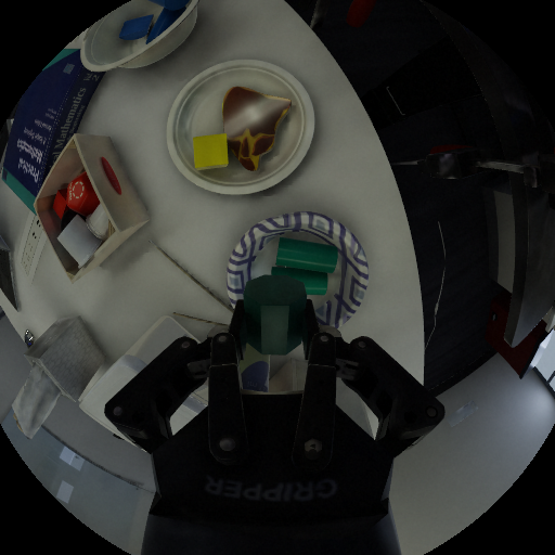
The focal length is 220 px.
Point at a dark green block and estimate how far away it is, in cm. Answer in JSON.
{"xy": [281, 333], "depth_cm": 12.5}
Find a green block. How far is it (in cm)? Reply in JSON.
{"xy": [301, 259], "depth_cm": 20.8}
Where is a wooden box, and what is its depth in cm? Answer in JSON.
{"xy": [111, 196], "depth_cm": 16.2}
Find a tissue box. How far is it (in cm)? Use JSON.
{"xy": [62, 359], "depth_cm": 22.2}
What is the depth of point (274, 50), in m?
0.138
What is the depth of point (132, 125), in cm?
16.8
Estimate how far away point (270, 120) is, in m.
0.164
